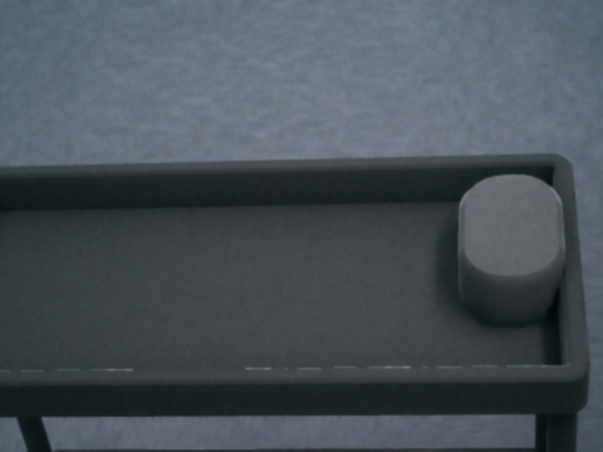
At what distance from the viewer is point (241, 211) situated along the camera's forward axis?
1025mm

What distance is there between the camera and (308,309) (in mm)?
950

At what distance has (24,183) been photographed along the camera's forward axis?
103.3 cm

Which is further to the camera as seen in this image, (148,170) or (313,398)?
(148,170)

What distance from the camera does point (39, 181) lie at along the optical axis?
3.380 ft

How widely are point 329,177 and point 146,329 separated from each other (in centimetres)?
16.1

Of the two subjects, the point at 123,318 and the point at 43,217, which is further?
the point at 43,217

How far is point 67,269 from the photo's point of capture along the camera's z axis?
3.278 feet

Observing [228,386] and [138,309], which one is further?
[138,309]

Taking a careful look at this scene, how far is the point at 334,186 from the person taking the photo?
1013mm

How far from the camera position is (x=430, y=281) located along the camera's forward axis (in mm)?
958

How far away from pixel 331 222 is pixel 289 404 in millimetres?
168

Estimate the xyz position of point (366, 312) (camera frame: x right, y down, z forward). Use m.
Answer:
(0.040, 0.053, 0.944)

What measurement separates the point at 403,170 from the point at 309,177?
6.3cm

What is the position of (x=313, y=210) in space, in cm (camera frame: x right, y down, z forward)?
(0.8, -1.1, 102.0)

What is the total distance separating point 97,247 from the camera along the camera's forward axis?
3.320 ft

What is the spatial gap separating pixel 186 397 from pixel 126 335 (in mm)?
84
